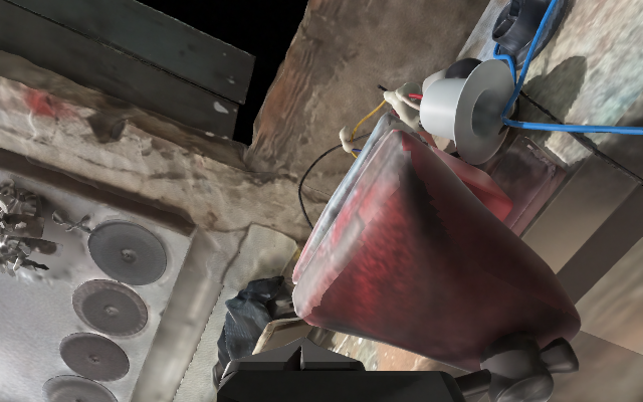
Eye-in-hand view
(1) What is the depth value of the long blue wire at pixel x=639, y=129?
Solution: Roughly 214 mm.
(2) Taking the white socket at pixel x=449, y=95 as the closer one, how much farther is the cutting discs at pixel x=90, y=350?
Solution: Roughly 424 mm.
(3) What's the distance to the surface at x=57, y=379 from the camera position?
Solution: 751 mm from the camera.
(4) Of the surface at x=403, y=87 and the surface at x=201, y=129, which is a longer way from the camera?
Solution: It would be the surface at x=201, y=129.
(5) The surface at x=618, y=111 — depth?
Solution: Roughly 221 mm from the viewpoint.
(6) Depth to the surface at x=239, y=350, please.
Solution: I'd say 589 mm.
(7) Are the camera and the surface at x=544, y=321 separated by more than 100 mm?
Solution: yes
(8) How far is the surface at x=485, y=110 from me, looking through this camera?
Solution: 304 mm or so.
